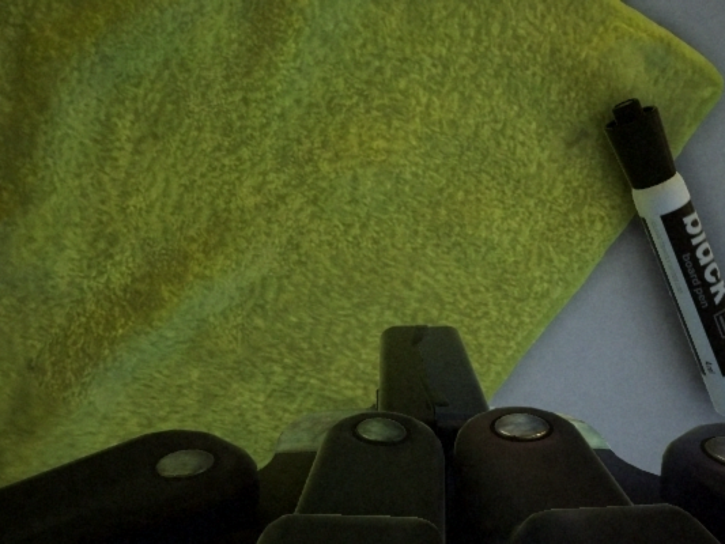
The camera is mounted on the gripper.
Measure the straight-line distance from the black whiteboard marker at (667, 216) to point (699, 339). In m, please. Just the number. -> 0.047
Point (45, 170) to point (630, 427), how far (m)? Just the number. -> 0.235
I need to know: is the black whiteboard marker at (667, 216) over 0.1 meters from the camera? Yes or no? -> yes
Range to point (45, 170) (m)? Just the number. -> 0.271
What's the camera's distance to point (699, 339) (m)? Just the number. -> 0.264
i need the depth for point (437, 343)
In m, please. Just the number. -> 0.104
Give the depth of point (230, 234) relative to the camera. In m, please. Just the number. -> 0.276
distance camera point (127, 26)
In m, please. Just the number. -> 0.258
